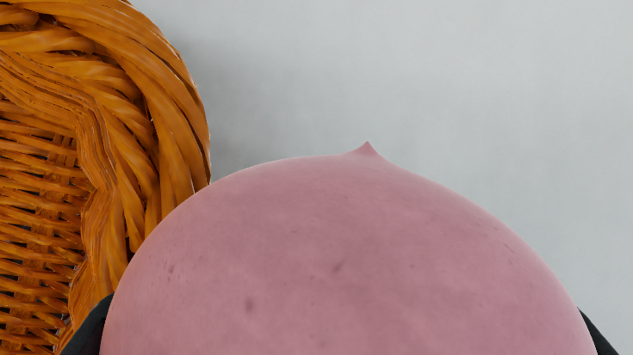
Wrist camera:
How far ahead of the fingertips is the orange-brown wicker basket @ [15, 58], measured along the gripper's pointing direction?
Answer: 57 millimetres.
In the left-right direction, how far is the orange-brown wicker basket @ [15, 58] from the fingers?
Answer: Left by 65 millimetres.
